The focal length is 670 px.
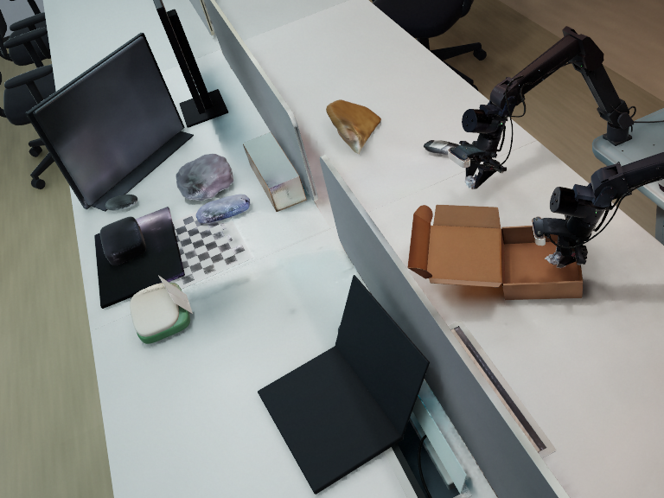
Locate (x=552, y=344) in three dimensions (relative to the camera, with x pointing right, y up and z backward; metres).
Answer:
(0.511, -0.222, -1.564)

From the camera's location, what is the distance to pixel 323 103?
2518 millimetres

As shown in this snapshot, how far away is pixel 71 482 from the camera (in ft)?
8.07

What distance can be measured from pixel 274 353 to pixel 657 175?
0.98 meters

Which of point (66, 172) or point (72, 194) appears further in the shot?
point (72, 194)

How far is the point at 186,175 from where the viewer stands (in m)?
2.24

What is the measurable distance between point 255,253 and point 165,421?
57.3cm

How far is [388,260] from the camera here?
1.42 metres

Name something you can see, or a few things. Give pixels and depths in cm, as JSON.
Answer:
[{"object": "monitor", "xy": [94, 113], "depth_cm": 224.4}, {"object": "checkered sheet", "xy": [209, 259], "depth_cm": 202.4}, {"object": "dark case", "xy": [124, 244], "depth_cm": 205.6}, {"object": "open laptop", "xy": [332, 412], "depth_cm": 153.9}]

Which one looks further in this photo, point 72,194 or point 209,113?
point 209,113

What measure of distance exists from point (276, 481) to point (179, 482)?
0.23 metres

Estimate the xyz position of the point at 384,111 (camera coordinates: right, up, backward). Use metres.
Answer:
(0.186, 0.486, -2.392)

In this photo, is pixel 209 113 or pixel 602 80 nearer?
pixel 602 80

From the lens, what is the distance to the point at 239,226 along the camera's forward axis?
210.8cm

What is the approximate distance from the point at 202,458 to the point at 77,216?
1.15 metres

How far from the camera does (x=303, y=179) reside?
6.933ft

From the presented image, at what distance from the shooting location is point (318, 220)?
2.05 metres

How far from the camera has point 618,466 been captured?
4.371 feet
